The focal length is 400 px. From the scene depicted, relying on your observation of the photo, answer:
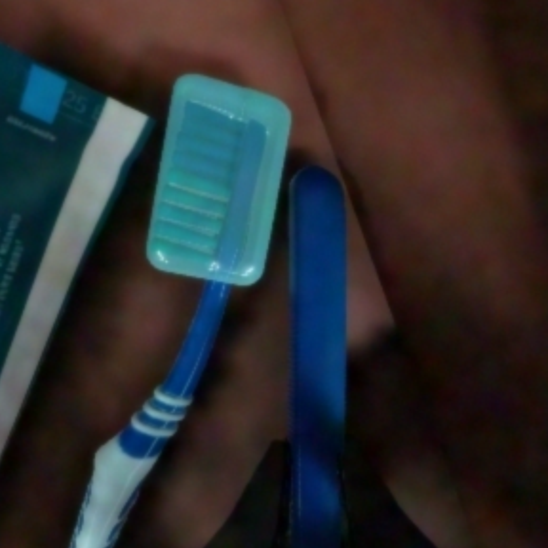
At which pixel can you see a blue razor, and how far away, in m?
(316, 189), 0.085 m

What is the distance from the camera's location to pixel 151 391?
0.291 feet

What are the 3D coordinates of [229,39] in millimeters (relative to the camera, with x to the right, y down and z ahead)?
(-9, -48, 92)

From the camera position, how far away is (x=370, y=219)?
9.4 cm

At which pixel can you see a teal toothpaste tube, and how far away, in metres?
(2,200), 0.068 metres

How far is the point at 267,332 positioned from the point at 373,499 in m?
0.04

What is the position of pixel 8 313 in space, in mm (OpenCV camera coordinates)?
(-44, 8, 68)

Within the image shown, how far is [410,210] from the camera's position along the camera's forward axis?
0.08 m

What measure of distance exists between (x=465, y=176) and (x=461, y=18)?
0.066 feet

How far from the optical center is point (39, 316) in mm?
72

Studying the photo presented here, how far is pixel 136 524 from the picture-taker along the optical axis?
88 mm

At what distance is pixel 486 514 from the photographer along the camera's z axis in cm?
9.6

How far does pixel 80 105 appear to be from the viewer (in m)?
0.08

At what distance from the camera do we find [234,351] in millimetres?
93
